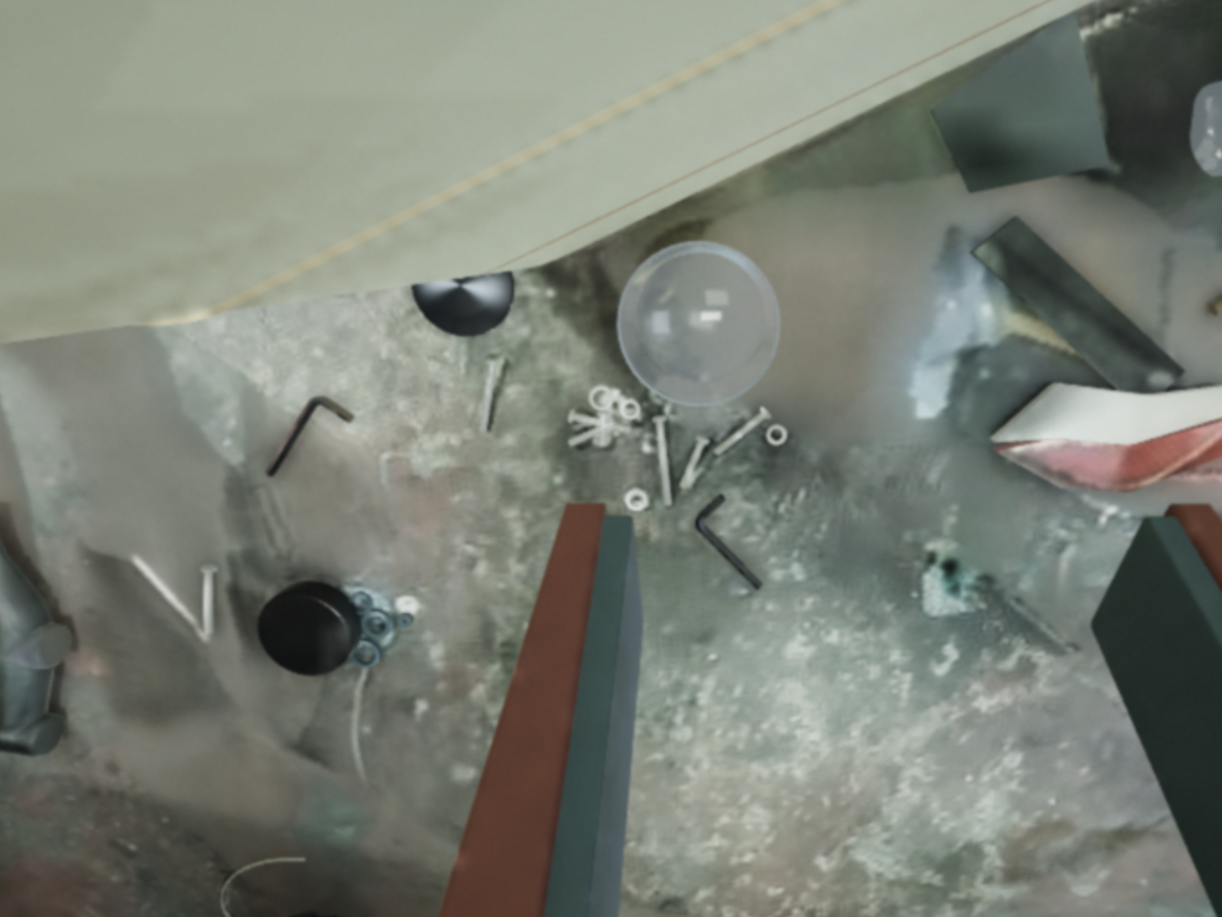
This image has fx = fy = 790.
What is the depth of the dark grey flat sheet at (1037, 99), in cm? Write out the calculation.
True span ≈ 6.7 cm
Edge pixels: (936, 124), (1092, 87)
Apparent span = sqrt((1092 - 936)^2 + (124 - 87)^2) = 160 px
Distance from the camera = focal length * true span / apparent span = 790 * 6.7 / 160 = 33.1 cm
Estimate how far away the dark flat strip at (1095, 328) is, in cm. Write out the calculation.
True span ≈ 11.3 cm
Edge pixels: (992, 233), (1163, 391)
Apparent span = sqrt((1163 - 992)^2 + (391 - 233)^2) = 233 px
Distance from the camera = focal length * true span / apparent span = 790 * 11.3 / 233 = 38.3 cm
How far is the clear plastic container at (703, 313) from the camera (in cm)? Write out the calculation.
True span ≈ 6.9 cm
Edge pixels: (698, 240), (698, 405)
Apparent span = 405 - 240 = 165 px
Distance from the camera = focal length * true span / apparent span = 790 * 6.9 / 165 = 33.0 cm
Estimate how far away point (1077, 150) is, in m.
0.346
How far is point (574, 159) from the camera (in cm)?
12.6
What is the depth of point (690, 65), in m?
0.101
